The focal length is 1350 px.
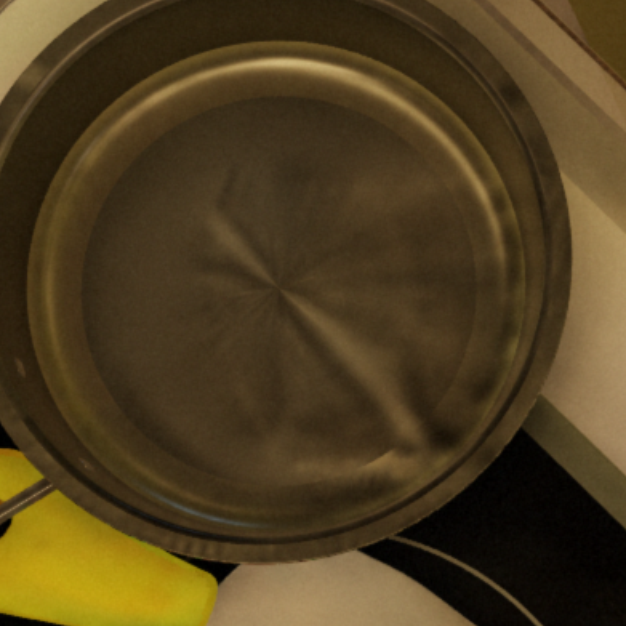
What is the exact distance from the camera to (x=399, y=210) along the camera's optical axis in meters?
0.248

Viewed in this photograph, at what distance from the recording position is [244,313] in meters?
0.246

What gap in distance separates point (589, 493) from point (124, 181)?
4.02 inches

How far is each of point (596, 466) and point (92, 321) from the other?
0.095m

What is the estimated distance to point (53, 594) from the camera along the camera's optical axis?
22.8cm

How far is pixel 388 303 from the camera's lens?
0.245 m

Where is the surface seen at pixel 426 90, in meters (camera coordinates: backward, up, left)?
(-0.246, 0.040, -0.021)

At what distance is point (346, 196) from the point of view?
0.249m

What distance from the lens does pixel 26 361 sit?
23.5 centimetres

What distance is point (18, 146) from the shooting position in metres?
0.229

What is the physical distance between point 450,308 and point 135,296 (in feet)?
0.188

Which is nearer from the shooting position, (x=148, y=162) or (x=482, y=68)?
(x=482, y=68)

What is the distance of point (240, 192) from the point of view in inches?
9.86

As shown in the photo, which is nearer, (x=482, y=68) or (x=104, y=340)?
(x=482, y=68)

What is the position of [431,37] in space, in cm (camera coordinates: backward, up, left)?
(-22.5, 4.5, -2.0)
